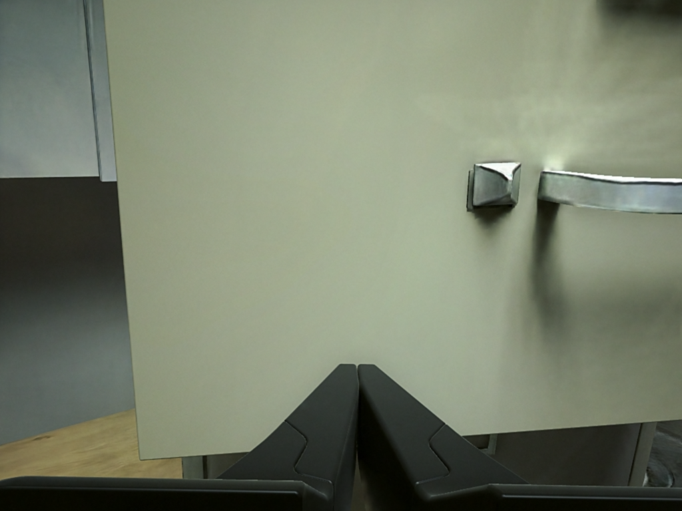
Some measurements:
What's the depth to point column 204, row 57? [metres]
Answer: 0.123 metres
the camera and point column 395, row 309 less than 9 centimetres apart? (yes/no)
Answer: no
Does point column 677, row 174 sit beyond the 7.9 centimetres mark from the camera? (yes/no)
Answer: yes
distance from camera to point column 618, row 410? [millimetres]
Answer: 177 millimetres
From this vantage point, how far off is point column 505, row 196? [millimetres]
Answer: 139 millimetres
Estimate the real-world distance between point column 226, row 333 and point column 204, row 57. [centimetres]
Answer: 7.9 centimetres
